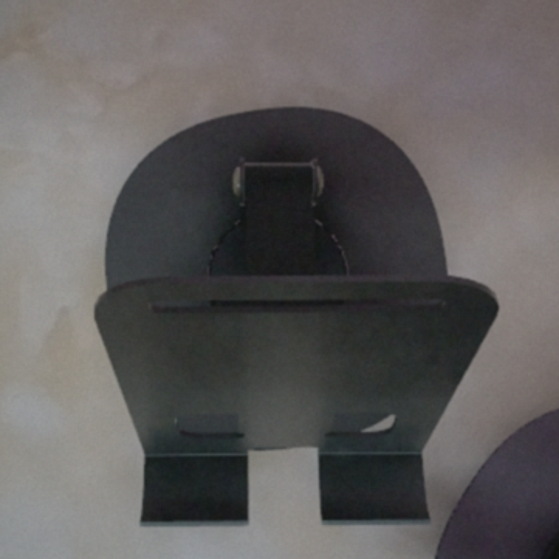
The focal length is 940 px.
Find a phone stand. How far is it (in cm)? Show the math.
Pixel: (302, 327)
Endpoints: (94, 318), (497, 314)
Size in pixels = √((497 − 94)² + (318 − 314)²) = 403 px
True size ≈ 5.8 cm
Depth = focal length × true size ÷ size in pixels = 940 × 5.8 ÷ 403 = 13.5 cm
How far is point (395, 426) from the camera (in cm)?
18.2
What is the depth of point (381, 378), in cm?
15.9
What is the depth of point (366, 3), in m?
0.23
